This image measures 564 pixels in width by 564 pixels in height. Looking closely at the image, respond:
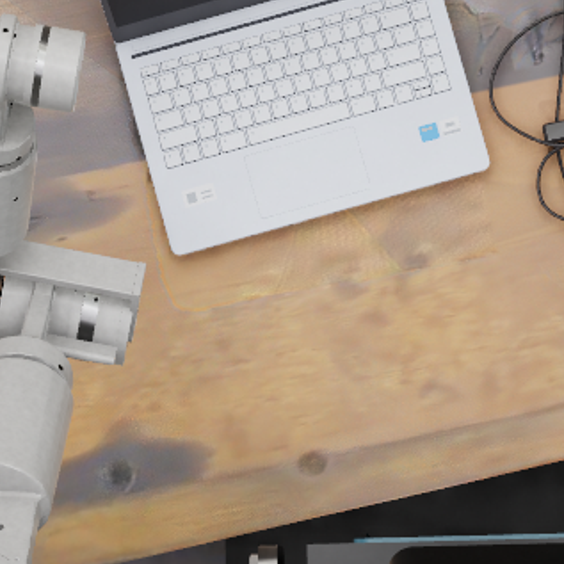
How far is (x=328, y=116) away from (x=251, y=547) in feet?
2.020

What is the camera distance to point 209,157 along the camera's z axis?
3.058 metres

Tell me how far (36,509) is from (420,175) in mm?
657

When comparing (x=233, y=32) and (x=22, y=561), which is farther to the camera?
(x=233, y=32)

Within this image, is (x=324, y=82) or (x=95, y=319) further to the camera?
(x=324, y=82)

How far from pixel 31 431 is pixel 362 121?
0.612 metres

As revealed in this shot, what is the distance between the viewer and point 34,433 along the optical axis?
2.591 m

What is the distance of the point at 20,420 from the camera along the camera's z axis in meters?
2.592

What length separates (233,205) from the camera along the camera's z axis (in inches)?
120.19

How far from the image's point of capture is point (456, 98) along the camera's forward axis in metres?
3.054

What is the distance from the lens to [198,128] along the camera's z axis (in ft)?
10.042

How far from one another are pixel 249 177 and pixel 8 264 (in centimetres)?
40.7

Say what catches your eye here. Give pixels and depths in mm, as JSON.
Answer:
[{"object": "silver laptop", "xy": [265, 125], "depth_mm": 3058}]

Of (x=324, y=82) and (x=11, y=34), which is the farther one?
(x=324, y=82)

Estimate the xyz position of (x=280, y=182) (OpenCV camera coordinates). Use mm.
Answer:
(-2, -96, 3053)

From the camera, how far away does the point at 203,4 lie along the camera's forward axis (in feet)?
10.005

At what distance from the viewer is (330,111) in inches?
120.36

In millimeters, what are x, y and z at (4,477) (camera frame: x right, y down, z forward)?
(-225, 159, 2561)
